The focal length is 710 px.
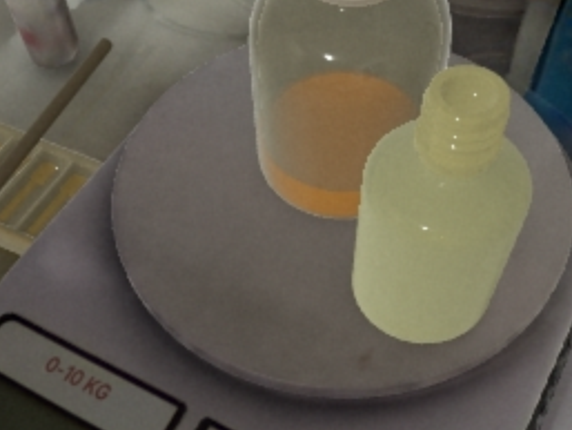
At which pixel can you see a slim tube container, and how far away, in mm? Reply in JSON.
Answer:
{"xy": [54, 18], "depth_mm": 316}

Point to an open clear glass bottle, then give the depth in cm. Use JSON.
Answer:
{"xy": [337, 14], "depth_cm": 18.2}

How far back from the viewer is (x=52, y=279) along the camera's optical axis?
0.229 metres

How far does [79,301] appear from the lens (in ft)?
0.732

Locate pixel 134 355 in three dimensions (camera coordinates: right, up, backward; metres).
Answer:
(-0.046, -0.043, -0.211)

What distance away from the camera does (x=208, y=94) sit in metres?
0.261

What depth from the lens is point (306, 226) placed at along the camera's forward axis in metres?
0.224

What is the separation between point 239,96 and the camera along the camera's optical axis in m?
0.260

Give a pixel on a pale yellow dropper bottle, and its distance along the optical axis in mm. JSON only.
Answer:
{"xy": [448, 219], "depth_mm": 159}

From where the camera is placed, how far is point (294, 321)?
20.2 cm

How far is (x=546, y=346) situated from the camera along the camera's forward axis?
20.5 cm

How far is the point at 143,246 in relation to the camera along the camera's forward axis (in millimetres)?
221
